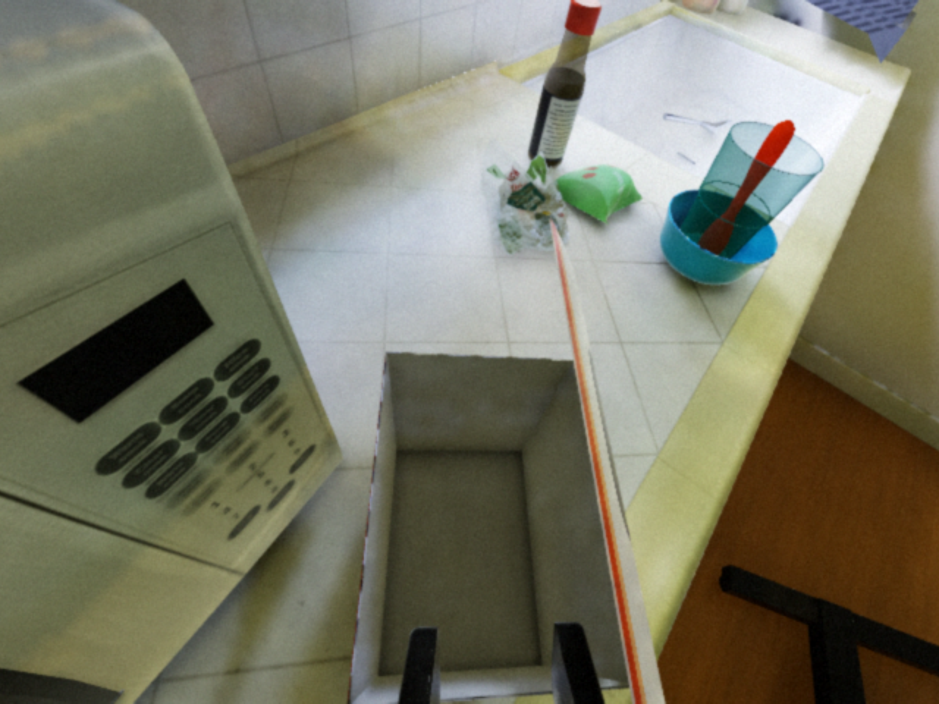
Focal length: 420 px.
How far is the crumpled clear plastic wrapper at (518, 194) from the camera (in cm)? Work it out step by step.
Real span ≈ 7.8 cm
Edges: (488, 203), (558, 184)
Span in pixels = √((558 - 488)² + (203 - 184)²) = 73 px
Depth = focal length · real span / span in pixels = 420 · 7.8 / 73 = 44.9 cm
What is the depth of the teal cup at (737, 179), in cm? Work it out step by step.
Real span ≈ 8.0 cm
Edges: (715, 157), (775, 216)
Span in pixels = √((775 - 715)² + (216 - 157)²) = 84 px
Depth = focal length · real span / span in pixels = 420 · 8.0 / 84 = 40.0 cm
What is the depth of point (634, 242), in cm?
48.2
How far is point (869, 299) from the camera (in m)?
1.347
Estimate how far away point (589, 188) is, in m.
0.498
